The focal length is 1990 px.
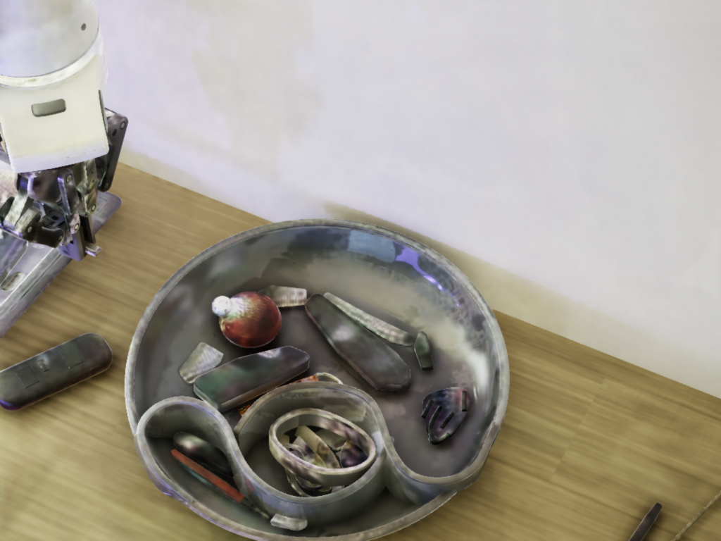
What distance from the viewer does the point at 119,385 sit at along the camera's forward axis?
4.851 ft

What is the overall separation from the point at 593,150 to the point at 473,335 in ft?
0.64

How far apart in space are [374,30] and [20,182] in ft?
0.88

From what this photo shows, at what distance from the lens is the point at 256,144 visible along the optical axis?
152.1 cm

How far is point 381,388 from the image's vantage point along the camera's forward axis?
146.1 centimetres

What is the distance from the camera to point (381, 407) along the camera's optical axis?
145.7cm

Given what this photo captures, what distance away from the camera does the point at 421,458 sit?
1422 mm

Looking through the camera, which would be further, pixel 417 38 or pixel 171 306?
pixel 171 306

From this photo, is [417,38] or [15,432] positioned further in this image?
[15,432]

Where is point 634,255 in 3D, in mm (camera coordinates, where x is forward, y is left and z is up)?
(1405, -193, 11)

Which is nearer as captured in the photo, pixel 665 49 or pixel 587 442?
pixel 665 49

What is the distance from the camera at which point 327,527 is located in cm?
137.9

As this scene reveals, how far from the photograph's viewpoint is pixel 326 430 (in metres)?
1.44

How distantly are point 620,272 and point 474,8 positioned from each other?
0.785ft

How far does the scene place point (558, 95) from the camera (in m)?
1.33

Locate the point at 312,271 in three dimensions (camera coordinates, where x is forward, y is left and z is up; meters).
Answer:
(1.519, 0.036, -0.001)

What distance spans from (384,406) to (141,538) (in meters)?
0.20
